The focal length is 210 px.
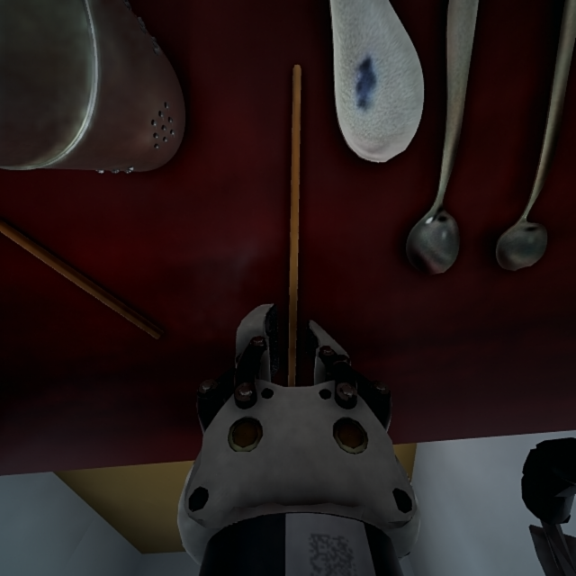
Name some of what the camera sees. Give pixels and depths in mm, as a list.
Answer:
- metal spoon (514,248): 156 mm
- white ceramic spoon (390,78): 114 mm

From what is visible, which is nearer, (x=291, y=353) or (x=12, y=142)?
(x=12, y=142)

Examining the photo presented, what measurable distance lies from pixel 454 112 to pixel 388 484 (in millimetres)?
177

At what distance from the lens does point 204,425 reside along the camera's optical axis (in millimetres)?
90

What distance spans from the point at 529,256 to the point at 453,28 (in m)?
0.149

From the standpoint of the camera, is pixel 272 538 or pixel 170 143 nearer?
pixel 272 538

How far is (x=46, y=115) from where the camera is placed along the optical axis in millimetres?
58

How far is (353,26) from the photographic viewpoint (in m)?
0.105

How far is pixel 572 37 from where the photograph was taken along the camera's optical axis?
107 millimetres

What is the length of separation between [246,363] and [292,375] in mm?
112

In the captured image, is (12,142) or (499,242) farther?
(499,242)

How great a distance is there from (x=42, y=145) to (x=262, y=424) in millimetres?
117

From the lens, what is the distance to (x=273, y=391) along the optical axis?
96 millimetres

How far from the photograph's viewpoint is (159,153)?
0.116 meters

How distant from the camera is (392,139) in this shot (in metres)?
0.123

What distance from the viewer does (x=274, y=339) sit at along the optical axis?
0.505ft

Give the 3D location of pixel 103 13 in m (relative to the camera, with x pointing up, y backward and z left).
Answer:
(0.082, -0.063, 0.055)

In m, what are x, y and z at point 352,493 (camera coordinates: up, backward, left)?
(-0.062, -0.064, -0.019)
